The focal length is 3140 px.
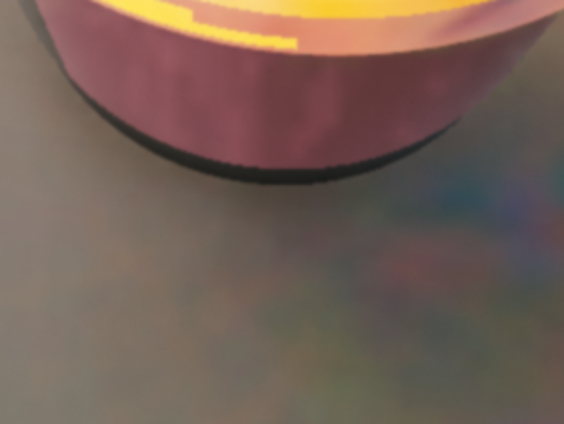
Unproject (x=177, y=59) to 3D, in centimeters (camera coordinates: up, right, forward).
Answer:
(1.4, -1.0, 28.9)

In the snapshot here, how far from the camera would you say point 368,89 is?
293 mm

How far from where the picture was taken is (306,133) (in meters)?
0.310

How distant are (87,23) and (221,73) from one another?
0.014 metres

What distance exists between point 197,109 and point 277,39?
48mm

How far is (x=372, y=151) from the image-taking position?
1.063 feet

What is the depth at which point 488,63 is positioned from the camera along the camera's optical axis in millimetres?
302

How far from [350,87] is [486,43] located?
13 mm

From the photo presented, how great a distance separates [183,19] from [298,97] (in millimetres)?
38

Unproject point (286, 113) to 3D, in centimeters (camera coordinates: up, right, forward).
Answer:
(0.9, 0.0, 30.1)

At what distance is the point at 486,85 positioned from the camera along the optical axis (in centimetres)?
31.8

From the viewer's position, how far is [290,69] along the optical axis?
28.4 centimetres

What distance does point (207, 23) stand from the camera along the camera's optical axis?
25.8 cm

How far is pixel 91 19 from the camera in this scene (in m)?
0.290

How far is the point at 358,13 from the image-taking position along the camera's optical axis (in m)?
0.254

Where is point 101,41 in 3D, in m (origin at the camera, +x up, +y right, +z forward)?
(0.016, -0.017, 0.296)

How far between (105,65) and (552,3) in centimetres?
6.0

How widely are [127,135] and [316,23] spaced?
8.6 cm
